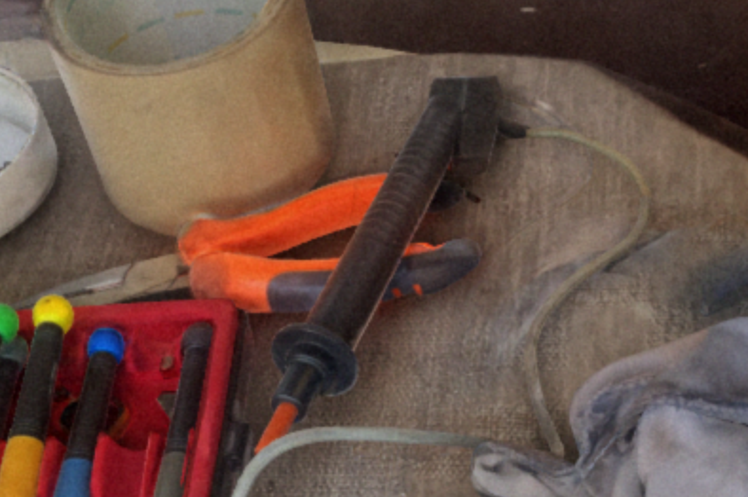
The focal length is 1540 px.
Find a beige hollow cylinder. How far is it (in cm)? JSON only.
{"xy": [156, 8], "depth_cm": 56.2}
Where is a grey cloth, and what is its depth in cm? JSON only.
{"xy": [731, 458], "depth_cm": 42.9}
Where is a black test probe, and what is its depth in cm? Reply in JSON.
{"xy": [445, 120], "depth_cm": 53.9}
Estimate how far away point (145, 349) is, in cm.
50.3
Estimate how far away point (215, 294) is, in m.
0.515
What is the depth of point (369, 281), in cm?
48.6
